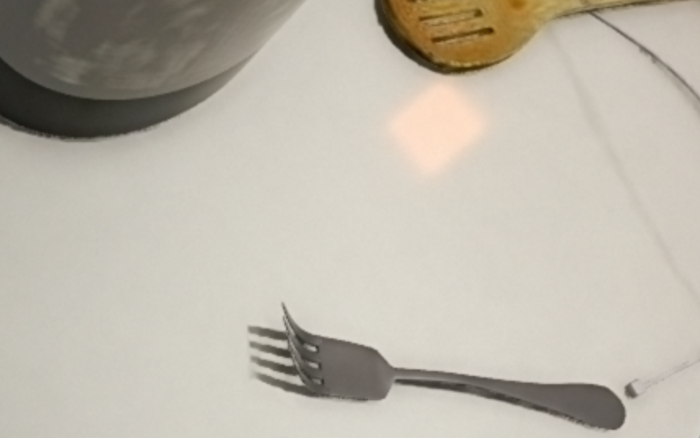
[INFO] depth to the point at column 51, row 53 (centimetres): 55.0
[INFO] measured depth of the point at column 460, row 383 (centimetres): 63.5
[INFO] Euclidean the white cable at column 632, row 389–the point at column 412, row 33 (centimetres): 19.7
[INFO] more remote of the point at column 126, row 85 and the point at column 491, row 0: point at column 491, row 0
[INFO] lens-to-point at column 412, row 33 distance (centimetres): 73.2
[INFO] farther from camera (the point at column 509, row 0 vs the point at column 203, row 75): point at column 509, row 0
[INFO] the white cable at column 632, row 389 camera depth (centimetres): 69.1
